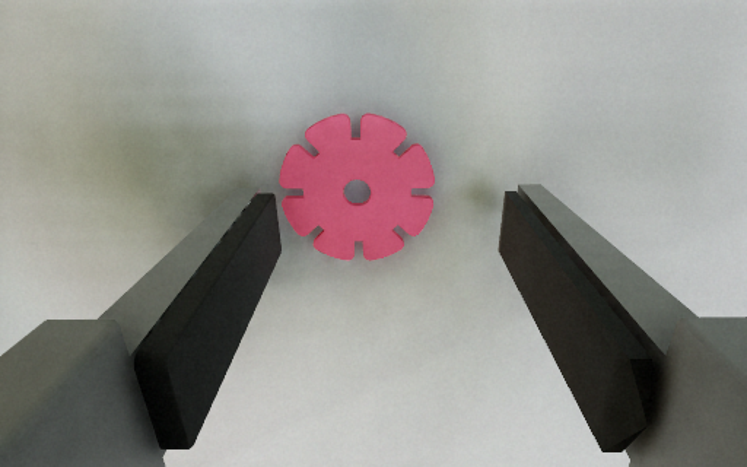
So how far away from us is the spot at [13, 0] in this picture?
Answer: 7.9 cm
Is 3.4 cm more than the distance from the fingertips to the spot at [101, 253]? Reply YES or NO.
Answer: NO
How far ahead of the fingertips is the pinkish red snowflake block, measured along the gripper's pointing direction?
Answer: 1.1 cm
